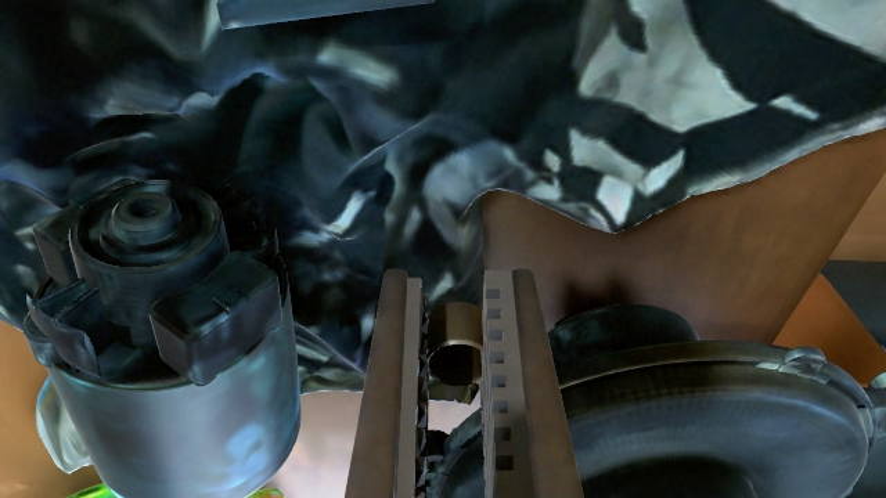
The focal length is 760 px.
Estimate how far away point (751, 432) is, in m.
0.229
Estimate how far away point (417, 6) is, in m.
0.190
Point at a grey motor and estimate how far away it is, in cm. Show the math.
Position in the image: (139, 386)
Edges: (24, 338), (294, 338)
Size in the image = 294 − 24 = 270 px
Real size ≈ 6.7 cm
Depth = focal length × real size / size in the image = 760 × 6.7 / 270 = 18.9 cm
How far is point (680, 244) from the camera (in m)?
0.281
